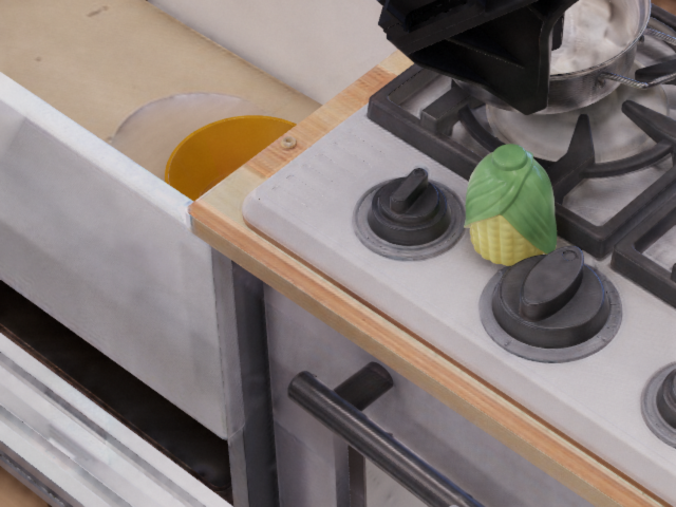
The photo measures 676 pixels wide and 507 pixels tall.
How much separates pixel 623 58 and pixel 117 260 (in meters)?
0.263

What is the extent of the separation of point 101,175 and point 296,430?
0.169 meters

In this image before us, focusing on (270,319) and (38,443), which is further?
(270,319)

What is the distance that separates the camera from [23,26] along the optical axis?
1.340 m

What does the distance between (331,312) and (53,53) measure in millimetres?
323

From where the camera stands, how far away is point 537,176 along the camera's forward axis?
3.412 feet

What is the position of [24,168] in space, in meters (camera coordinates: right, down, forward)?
(-0.150, -0.041, 1.202)

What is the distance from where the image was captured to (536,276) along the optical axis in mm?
1030

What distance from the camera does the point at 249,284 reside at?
116.3cm

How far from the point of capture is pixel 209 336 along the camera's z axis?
1.164 m

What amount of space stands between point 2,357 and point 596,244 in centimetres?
25.3

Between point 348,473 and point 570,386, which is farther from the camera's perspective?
point 348,473

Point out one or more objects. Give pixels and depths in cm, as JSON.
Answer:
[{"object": "stove knob", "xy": [532, 306], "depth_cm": 102.0}]

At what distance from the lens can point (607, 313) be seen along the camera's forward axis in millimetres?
1039

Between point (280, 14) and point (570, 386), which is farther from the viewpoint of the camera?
point (280, 14)

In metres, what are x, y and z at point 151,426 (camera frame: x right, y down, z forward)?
(-0.109, 0.101, 1.467)

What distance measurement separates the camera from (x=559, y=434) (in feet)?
3.328

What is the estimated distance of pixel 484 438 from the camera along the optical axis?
42.55 inches
